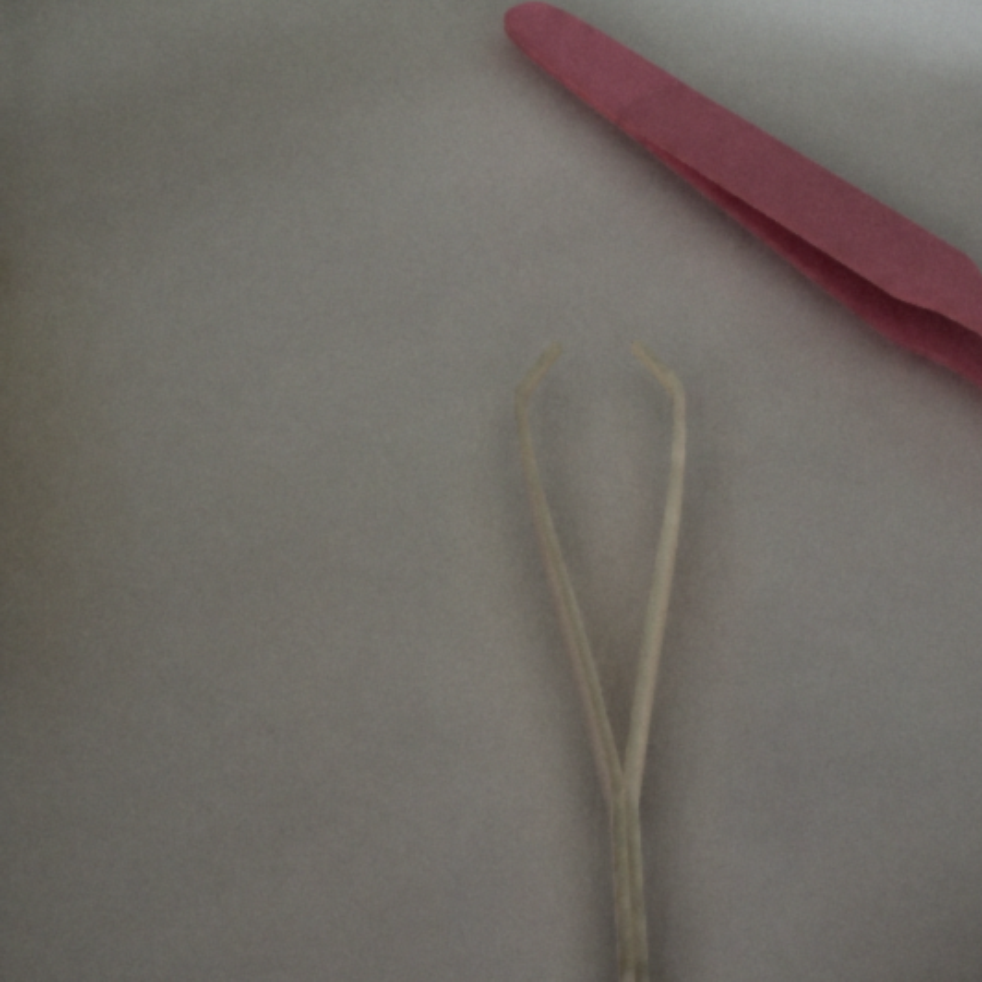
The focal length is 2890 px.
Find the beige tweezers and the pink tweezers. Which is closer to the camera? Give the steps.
Beige tweezers: pixel (619, 813), depth ≈ 24.0 cm
Pink tweezers: pixel (711, 139), depth ≈ 31.9 cm
Compare the depths: 24.0 < 31.9
Answer: beige tweezers
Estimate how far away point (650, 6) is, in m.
0.350
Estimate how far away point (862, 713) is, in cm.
26.0
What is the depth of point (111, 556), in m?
0.274
